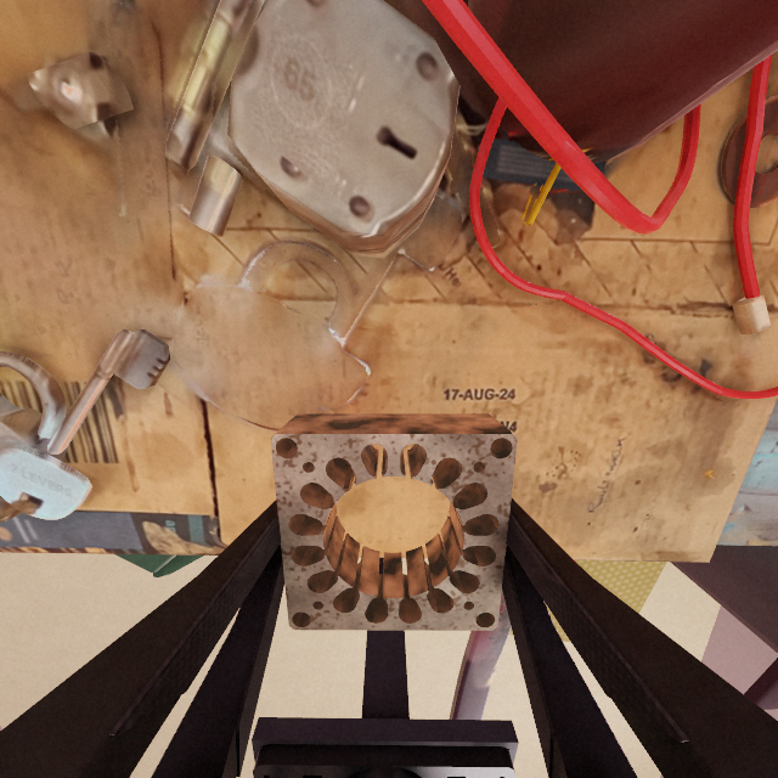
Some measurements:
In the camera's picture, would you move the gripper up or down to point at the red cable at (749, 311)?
Up
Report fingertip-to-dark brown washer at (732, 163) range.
21.6 centimetres
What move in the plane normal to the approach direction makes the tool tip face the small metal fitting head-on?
Left by 13.0 centimetres, up by 13.3 centimetres
